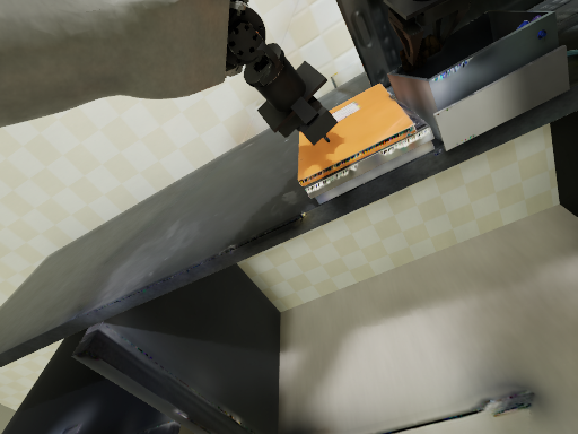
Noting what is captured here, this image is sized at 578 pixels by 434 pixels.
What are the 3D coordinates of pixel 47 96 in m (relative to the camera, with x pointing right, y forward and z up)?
(-0.170, 0.227, 0.085)

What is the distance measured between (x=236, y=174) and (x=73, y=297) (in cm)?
54.1

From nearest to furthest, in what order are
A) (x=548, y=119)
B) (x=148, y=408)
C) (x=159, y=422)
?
(x=548, y=119) → (x=159, y=422) → (x=148, y=408)

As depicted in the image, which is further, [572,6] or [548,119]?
[572,6]

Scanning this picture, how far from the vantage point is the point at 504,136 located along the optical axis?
48.4 centimetres

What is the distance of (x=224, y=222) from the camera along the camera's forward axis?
0.713 meters

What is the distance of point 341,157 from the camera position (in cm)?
51.3

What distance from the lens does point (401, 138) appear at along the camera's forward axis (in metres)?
0.481

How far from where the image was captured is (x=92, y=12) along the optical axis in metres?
0.230

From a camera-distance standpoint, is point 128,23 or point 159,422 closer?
point 128,23

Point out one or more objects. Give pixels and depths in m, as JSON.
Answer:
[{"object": "box", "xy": [461, 109], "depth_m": 0.449}, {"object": "notebooks", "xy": [392, 157], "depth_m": 0.495}]

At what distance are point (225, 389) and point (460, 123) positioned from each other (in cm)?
100.6

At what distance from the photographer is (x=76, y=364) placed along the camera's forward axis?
1.371m

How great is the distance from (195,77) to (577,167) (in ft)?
4.251

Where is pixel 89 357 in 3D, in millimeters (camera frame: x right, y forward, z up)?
(-444, 716, -313)

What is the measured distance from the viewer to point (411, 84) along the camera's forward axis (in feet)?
1.634

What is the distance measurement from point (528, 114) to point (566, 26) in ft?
0.854

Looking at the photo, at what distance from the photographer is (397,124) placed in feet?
1.627
